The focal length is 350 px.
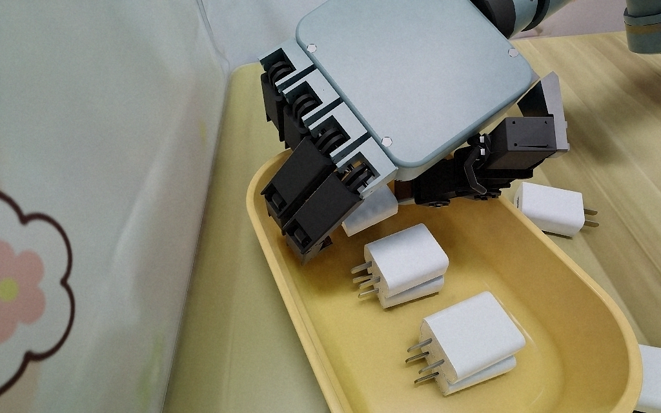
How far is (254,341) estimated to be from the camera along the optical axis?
250 mm

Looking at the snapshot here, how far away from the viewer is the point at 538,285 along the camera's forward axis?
0.227 metres

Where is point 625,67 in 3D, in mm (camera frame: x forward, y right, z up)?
(436, 373, 176)

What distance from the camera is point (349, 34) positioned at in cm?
18.8

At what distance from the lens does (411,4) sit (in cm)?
19.0

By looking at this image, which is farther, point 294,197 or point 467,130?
point 294,197

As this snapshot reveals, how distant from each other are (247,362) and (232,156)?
0.710 ft

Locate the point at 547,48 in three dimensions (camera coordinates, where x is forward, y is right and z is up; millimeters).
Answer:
(476, 298, 218)

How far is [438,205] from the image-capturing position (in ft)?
0.833

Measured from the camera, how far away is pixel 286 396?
0.227 m

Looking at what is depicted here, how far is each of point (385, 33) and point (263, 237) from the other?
0.142m

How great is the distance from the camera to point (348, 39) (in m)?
0.188

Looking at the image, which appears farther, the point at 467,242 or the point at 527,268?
the point at 467,242

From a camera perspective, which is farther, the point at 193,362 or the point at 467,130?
the point at 193,362

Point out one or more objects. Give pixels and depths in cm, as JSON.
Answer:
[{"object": "white plug", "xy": [392, 270], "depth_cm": 22.5}]

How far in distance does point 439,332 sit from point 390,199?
10.8cm

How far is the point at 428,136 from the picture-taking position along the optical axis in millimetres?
175

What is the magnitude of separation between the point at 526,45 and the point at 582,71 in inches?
3.35
